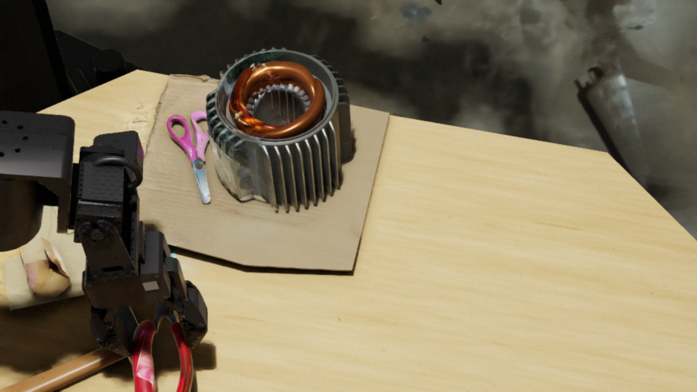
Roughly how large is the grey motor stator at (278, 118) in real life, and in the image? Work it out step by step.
Physical size ~ 18.9 cm
Edges: (274, 47), (284, 208)
Apparent size = sqrt((284 - 274)**2 + (208 - 47)**2) = 161 px
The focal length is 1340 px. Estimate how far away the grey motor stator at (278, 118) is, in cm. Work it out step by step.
Depth = focal length * physical size / apparent size = 1340 * 18.9 / 161 = 157.3 cm
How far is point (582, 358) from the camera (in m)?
1.502
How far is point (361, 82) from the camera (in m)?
2.660
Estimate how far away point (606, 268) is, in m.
1.564
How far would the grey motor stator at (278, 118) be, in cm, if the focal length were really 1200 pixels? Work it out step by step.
Depth = focal length * physical size / apparent size = 1200 * 18.9 / 161 = 140.9 cm
